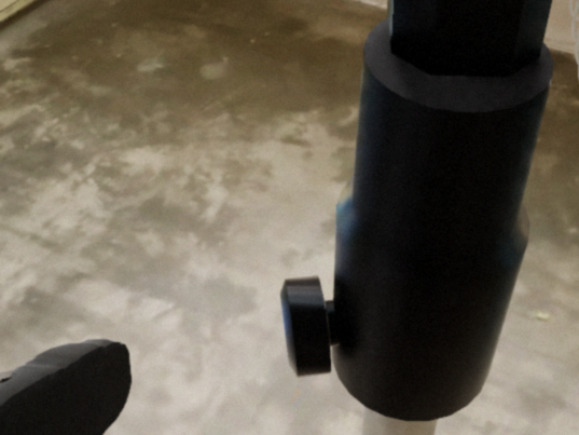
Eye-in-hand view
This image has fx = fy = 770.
Prompt: Give the distance from the end effector fingertips to the fan stand at 470,45.
Response: About 77 millimetres.

Prompt: Does the end effector have to travel left to line up with the spot at 485,9?
Response: Nope.

Prompt: Approach-axis distance from fingertips to the spot at 413,148, please.
Response: About 54 millimetres.

Prompt: How far the fingers are from the spot at 367,56?
Response: About 79 millimetres.

Prompt: In the left-right direction, how far is the spot at 413,148 from the fingers?
Response: 11 millimetres right.

Prompt: Please estimate how far the spot at 485,9 lies ahead of the gripper tips along its pointing axis.
Response: About 50 millimetres.

Prompt: To aim straight at the spot at 485,9, how far up or down in the gripper frame should the gripper travel?
Response: 57 millimetres up.

